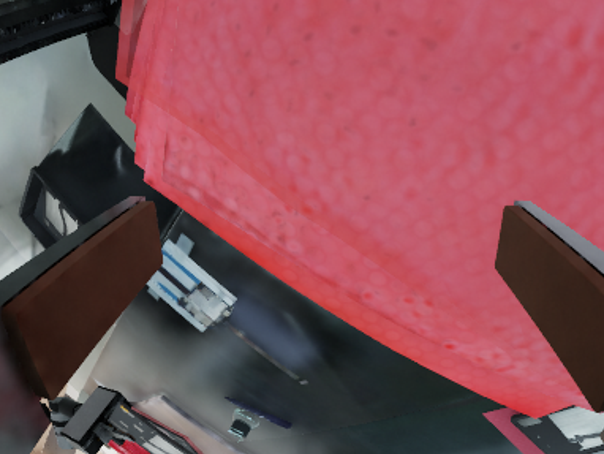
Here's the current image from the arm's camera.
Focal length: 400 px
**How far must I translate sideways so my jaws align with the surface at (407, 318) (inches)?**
1.4 inches to the right, more or less.

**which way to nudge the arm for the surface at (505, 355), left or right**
Right, judging by the image.

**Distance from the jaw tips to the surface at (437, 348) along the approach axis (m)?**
I'd say 0.088 meters.

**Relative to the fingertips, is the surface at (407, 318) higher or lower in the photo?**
In the photo, the surface at (407, 318) appears lower than the fingertips.

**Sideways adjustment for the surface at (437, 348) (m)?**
It comes to 0.054 meters to the right.

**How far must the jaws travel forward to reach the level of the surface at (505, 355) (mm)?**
Still 68 millimeters.

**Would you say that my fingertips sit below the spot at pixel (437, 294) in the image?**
No.

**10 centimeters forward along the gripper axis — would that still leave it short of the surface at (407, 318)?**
no

